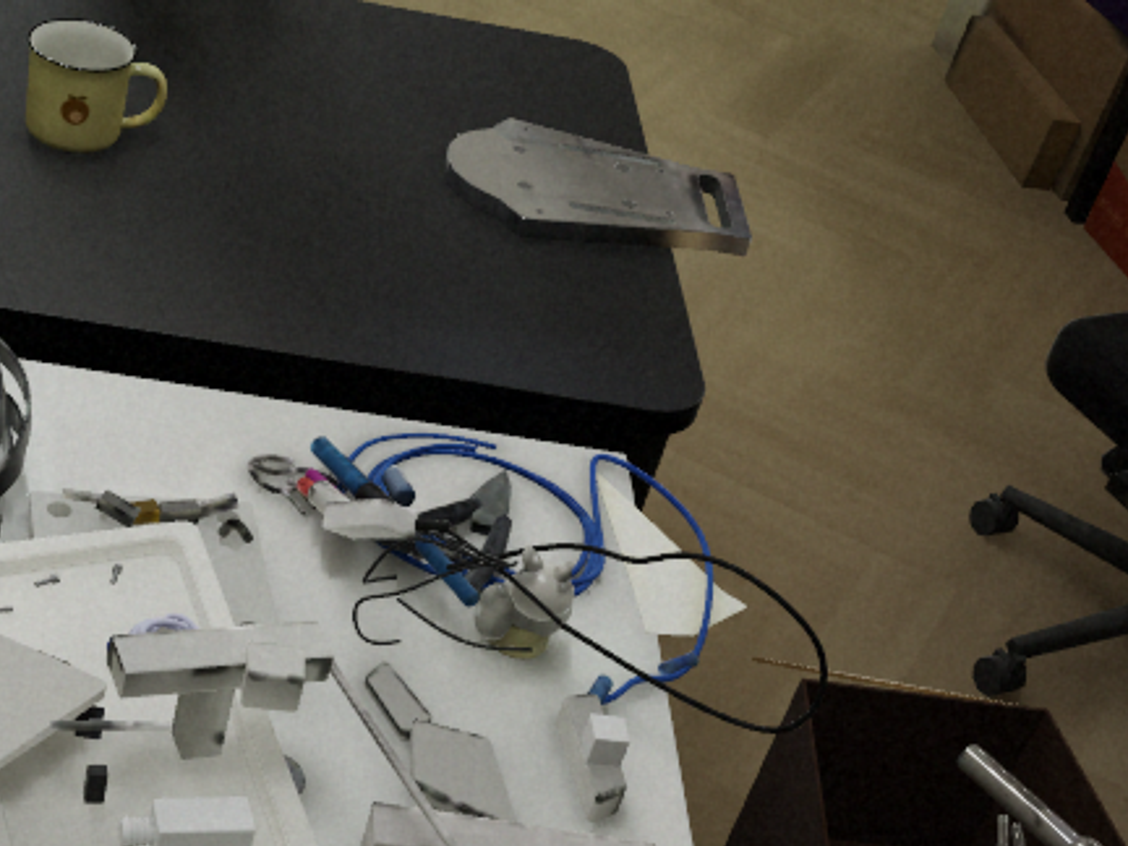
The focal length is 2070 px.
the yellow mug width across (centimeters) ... 12
